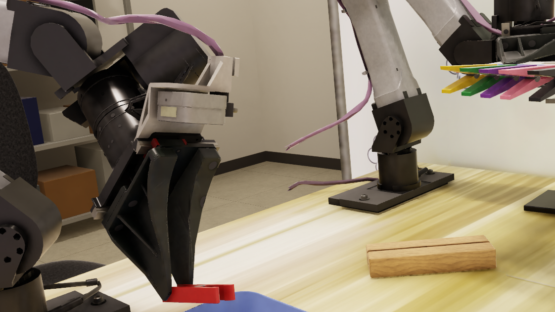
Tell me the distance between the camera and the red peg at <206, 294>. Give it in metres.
0.51
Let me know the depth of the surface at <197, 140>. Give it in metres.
0.56
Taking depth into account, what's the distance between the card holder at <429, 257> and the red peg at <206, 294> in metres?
0.31
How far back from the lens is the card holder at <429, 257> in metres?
0.73
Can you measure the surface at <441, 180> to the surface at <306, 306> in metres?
0.48
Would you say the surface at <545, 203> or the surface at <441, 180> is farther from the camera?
surface at <441, 180>
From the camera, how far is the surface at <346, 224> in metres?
0.94
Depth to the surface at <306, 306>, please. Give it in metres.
0.68
